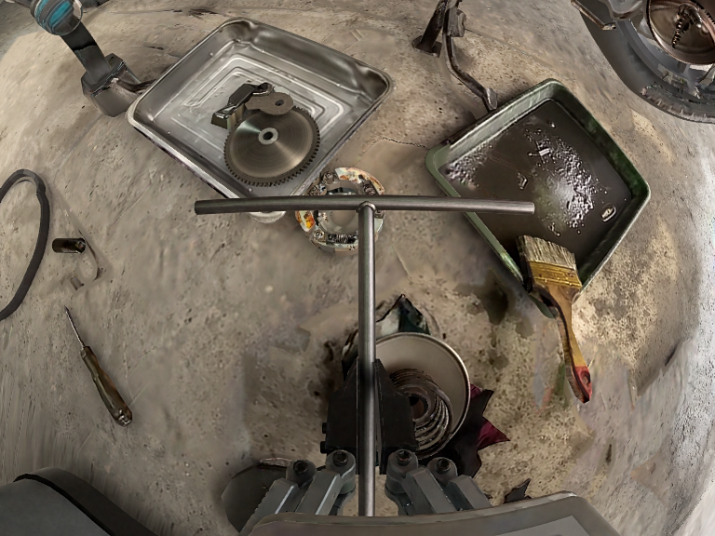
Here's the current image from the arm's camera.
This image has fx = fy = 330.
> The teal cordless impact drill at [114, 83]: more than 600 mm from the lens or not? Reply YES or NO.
NO.
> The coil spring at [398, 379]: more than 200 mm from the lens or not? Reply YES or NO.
YES.
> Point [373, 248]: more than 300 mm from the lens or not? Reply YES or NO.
NO.
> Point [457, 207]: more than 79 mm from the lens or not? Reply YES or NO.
YES.
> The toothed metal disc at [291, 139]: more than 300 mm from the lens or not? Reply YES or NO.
YES.
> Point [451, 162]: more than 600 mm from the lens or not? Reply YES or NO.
NO.
